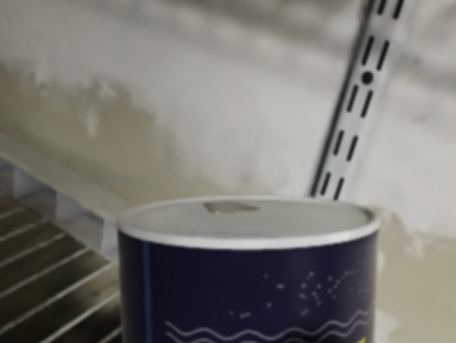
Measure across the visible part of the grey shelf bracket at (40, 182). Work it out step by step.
Actual size ≈ 4.4 cm
Opposite edges: (25, 207), (54, 161)
Size in the image = √((54 - 25)² + (207 - 161)²) = 54 px
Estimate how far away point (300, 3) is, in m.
0.38
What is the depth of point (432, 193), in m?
0.38
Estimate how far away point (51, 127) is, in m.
0.52
